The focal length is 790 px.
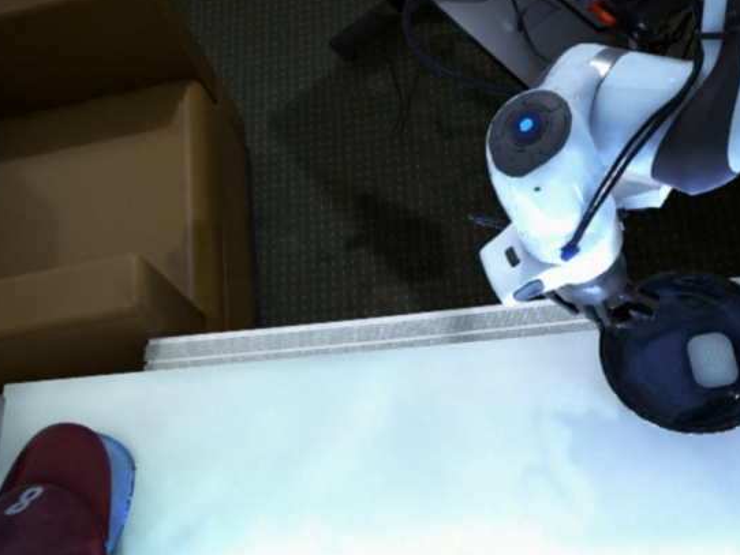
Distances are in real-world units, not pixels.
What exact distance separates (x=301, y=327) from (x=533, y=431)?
1.424 feet

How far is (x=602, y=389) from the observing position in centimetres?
93.8

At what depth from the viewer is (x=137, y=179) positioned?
5.301ft

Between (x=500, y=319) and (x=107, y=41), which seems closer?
(x=500, y=319)

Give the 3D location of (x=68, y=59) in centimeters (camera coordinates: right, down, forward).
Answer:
(-61.2, -44.4, 162.0)

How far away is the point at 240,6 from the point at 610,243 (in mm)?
1899

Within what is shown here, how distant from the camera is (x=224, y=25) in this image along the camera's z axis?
2314 millimetres

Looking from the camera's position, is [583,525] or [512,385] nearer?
[583,525]

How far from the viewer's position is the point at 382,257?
1923 mm

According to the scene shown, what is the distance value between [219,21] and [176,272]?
1.10 meters

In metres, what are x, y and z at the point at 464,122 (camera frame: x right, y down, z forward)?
(0.243, -0.398, 2.026)

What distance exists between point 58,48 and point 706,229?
1.44 m

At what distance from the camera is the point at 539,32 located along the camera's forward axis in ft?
3.91

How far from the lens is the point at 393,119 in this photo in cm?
207.2

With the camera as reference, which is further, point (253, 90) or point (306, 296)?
point (253, 90)

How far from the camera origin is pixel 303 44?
7.311ft

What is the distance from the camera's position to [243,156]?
6.456 ft

